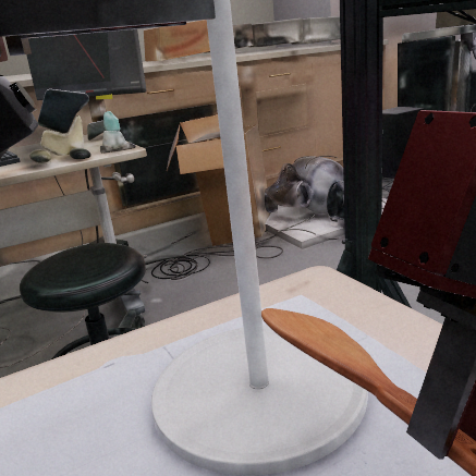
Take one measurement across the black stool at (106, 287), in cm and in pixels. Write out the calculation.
True span ≈ 25.6 cm
Edge pixels: (43, 310), (144, 274)
Span in the image = sqrt((144 - 43)^2 + (310 - 274)^2) = 107 px
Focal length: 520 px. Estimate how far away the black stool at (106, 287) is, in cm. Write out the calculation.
Depth = focal length * true span / span in the image = 520 * 25.6 / 107 = 124.4 cm
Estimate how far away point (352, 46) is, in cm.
132.0
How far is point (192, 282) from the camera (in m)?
2.198
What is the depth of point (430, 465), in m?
0.410
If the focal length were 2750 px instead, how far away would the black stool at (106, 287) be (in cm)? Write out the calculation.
Depth = focal length * true span / span in the image = 2750 * 25.6 / 107 = 657.9 cm
